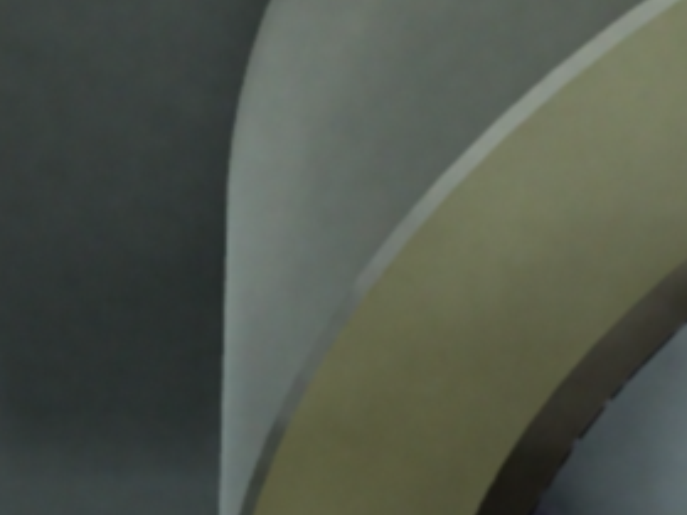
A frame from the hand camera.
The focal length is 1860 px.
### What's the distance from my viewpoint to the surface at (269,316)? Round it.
0.10 m.

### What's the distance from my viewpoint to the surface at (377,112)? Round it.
0.10 m.

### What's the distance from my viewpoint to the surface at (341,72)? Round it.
0.11 m.

